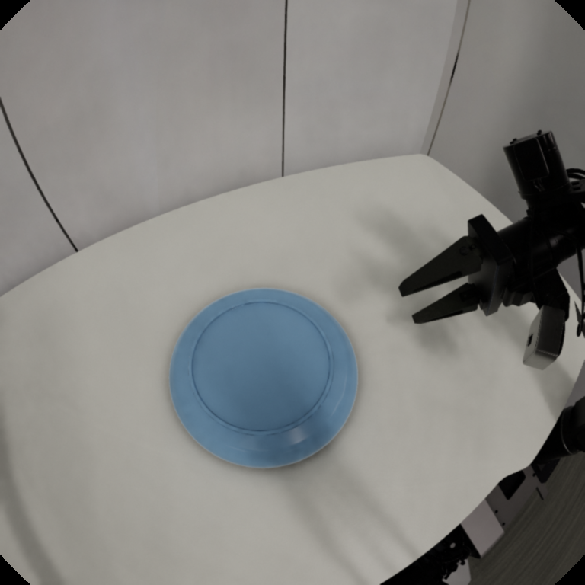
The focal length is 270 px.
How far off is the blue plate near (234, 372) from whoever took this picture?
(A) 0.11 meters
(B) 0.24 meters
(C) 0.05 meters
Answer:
B
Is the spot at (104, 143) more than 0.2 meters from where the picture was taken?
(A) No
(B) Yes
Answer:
B
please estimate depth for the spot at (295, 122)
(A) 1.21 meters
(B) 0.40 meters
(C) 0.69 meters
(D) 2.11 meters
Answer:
B
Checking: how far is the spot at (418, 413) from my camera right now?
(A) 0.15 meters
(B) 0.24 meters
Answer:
B
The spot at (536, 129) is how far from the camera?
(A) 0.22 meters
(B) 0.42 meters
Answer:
B
